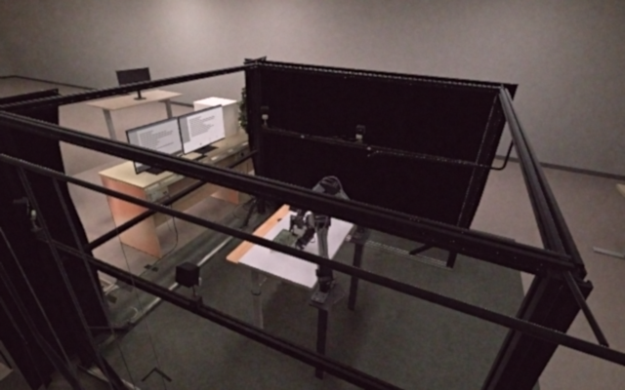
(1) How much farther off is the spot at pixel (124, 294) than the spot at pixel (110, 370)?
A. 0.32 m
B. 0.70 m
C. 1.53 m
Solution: B
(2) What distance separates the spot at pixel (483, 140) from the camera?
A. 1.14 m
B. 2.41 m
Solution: B
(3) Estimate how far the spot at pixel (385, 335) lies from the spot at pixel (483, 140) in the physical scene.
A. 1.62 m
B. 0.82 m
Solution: A
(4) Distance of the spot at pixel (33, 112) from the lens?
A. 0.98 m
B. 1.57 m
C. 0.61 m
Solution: B
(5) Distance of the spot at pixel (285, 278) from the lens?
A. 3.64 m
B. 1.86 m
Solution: B
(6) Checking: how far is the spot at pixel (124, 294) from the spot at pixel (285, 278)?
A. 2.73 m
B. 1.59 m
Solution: B
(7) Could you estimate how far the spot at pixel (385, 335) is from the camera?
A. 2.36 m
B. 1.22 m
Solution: A
